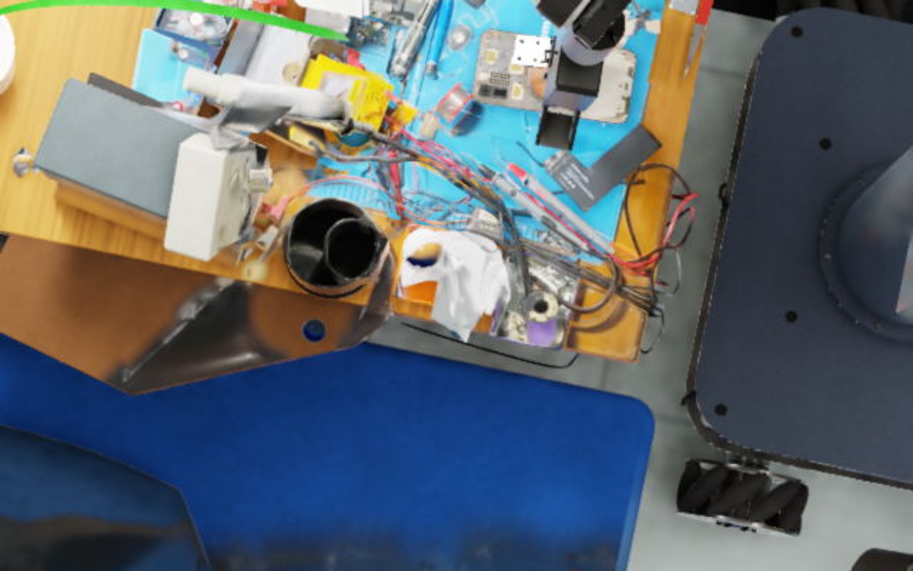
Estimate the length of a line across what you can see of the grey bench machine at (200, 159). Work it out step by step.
Physical size ≈ 16.3 cm
Endpoints: (184, 255), (215, 74)
Size in pixels = √((215 − 184)² + (255 − 74)²) = 184 px
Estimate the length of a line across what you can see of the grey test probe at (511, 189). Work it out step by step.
Physical size ≈ 14.6 cm
Endpoints: (463, 154), (586, 244)
Size in pixels = √((586 − 463)² + (244 − 154)²) = 152 px
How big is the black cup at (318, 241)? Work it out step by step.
Physical size ≈ 9.8 cm
Endpoints: (286, 225), (380, 272)
Size in pixels = √((380 − 286)² + (272 − 225)²) = 105 px
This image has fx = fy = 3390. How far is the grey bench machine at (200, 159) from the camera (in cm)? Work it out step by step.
Distance from the camera = focal length × physical size ÷ size in pixels = 3390 × 16.3 ÷ 184 = 300.3 cm
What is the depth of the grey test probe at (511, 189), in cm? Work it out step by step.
Distance from the camera = focal length × physical size ÷ size in pixels = 3390 × 14.6 ÷ 152 = 325.6 cm
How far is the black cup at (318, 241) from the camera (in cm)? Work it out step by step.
Distance from the camera = focal length × physical size ÷ size in pixels = 3390 × 9.8 ÷ 105 = 316.4 cm
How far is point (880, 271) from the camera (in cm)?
334.5
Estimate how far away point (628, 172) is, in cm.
325.1
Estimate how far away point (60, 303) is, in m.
3.241
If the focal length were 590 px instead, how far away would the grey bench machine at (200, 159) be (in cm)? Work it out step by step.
Distance from the camera = focal length × physical size ÷ size in pixels = 590 × 16.3 ÷ 184 = 52.3 cm
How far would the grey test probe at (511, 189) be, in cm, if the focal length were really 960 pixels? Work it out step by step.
Distance from the camera = focal length × physical size ÷ size in pixels = 960 × 14.6 ÷ 152 = 92.2 cm
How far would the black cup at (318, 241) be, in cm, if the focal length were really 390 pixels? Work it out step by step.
Distance from the camera = focal length × physical size ÷ size in pixels = 390 × 9.8 ÷ 105 = 36.4 cm
